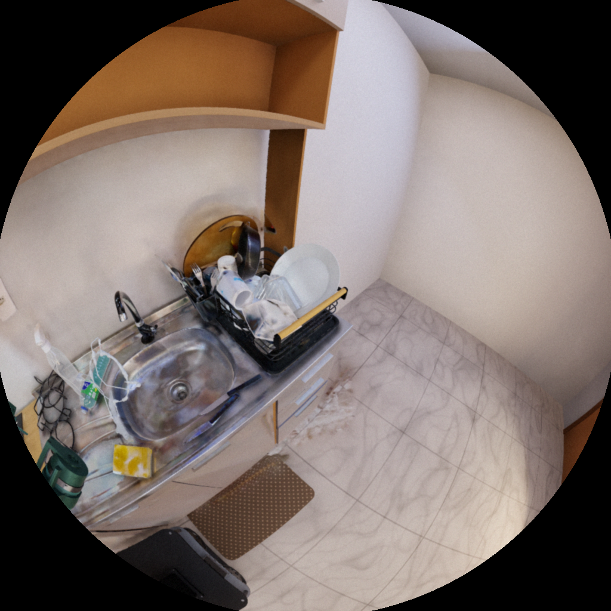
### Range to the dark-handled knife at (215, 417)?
Around 0.447 m

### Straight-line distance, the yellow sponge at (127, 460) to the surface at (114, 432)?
Around 0.104 m

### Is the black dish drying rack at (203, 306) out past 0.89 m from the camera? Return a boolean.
False

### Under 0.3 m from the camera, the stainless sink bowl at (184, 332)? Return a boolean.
False

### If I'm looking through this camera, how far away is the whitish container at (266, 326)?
Around 0.480 m

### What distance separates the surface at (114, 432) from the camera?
Around 0.338 m

